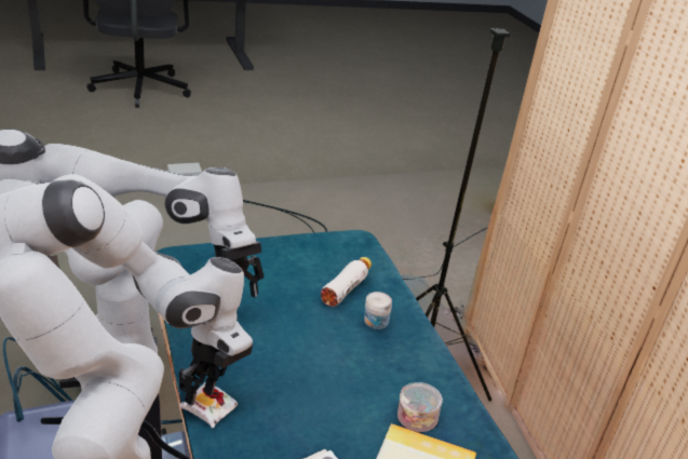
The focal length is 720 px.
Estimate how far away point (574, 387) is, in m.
2.42
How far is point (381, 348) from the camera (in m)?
1.95
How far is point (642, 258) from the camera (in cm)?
205.3
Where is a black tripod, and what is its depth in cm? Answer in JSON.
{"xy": [497, 32], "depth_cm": 228.1}
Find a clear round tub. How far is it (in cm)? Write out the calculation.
Position in the image: (422, 424)
Endpoints: (397, 414), (437, 421)
Span in pixels = √((437 - 397)² + (421 - 414)²) = 41 px
Real span ≈ 9.7 cm
Depth = focal length · real span / span in pixels = 720 · 9.7 / 41 = 170.3 cm
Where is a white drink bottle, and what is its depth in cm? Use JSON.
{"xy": [353, 274], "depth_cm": 210.6}
